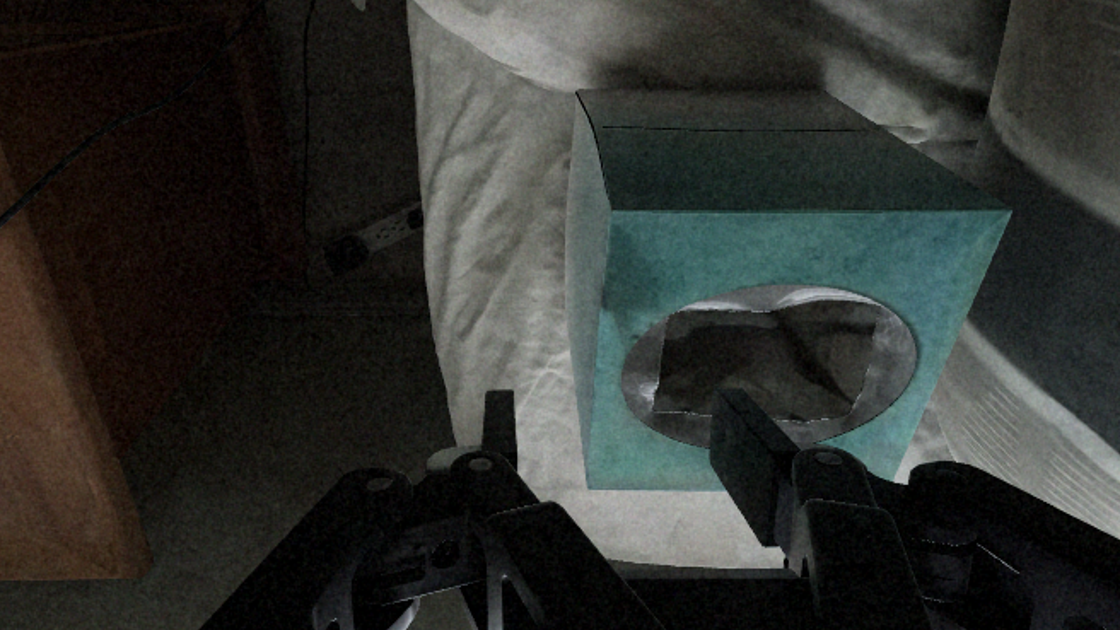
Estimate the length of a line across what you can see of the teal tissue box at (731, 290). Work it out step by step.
Actual span ≈ 13.9 cm
Endpoints: (565, 290), (978, 290)
Span in the image = 978 − 565 = 413 px
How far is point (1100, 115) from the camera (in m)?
0.188
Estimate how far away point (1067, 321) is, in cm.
20.7
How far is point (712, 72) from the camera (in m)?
0.277
